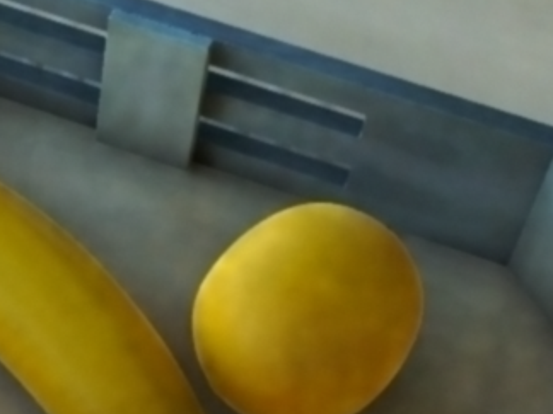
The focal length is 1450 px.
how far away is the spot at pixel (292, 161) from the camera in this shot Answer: 44.2 centimetres.
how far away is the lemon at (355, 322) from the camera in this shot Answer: 35.4 centimetres.
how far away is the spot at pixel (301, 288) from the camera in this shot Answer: 35.1 centimetres.
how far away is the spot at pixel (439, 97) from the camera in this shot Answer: 41.2 centimetres.
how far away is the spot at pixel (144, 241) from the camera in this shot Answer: 42.1 centimetres.
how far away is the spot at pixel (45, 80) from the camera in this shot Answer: 44.9 centimetres.
